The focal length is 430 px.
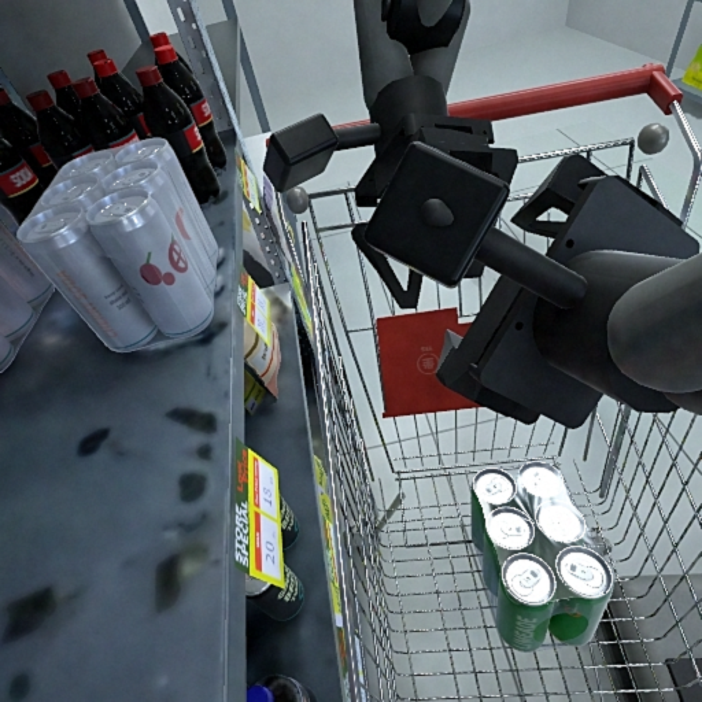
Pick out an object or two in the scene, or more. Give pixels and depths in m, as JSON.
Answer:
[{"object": "shopping cart", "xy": [406, 377], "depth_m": 0.626}, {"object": "dark soda bottle", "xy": [103, 117], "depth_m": 0.557}]

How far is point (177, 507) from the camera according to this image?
315mm

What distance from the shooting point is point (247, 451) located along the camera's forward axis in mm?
369

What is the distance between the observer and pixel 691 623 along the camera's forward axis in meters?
0.75

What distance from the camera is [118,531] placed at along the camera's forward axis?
0.31 meters

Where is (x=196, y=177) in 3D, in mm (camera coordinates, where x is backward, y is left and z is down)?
(-603, 214, -241)

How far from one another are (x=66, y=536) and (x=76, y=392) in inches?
5.85

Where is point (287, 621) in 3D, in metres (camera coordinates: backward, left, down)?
(-0.594, 0.087, 0.370)

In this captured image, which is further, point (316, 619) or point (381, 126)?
point (316, 619)

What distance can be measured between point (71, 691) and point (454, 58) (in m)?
0.47

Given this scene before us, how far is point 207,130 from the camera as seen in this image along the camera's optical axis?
2.164 feet

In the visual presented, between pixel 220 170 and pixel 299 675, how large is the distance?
739mm

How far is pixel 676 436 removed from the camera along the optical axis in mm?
1180

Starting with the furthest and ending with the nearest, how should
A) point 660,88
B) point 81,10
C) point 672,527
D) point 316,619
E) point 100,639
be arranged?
point 81,10
point 672,527
point 316,619
point 660,88
point 100,639

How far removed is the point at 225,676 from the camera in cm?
24.1

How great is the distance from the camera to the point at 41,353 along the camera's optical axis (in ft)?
1.52

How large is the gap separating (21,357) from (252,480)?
0.31 m

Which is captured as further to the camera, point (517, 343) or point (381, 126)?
point (381, 126)
